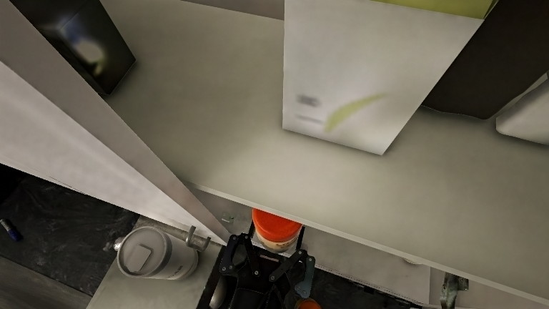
**Question:** What is the depth value of the sugar container at column 169, row 258 in metres?
**Answer:** Roughly 0.42 metres

**Question:** The spot at pixel column 446, row 170: less than 0.1 metres from camera?
**Answer:** No

**Question:** Need depth of the spot at pixel column 75, row 88 from the camera. [metres]
**Answer:** Roughly 0.12 metres

